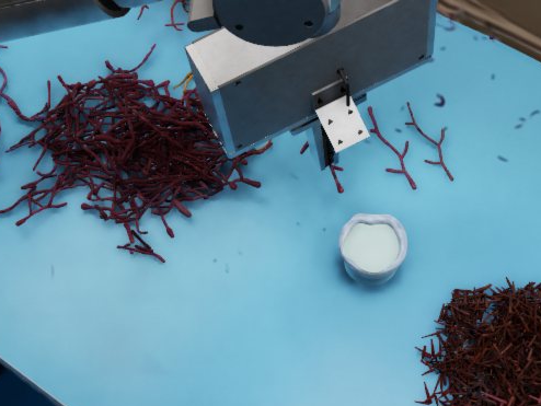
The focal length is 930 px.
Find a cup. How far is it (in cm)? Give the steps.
Position in the image: (384, 244)
Opposite edges: (372, 214), (372, 285)
Apparent size = 285 - 214 = 71 px
Real size ≈ 5.8 cm
Distance = focal length × real size / apparent size = 930 × 5.8 / 71 = 76.0 cm
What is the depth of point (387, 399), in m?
0.732
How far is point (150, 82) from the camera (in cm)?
86.0
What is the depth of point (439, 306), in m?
0.759
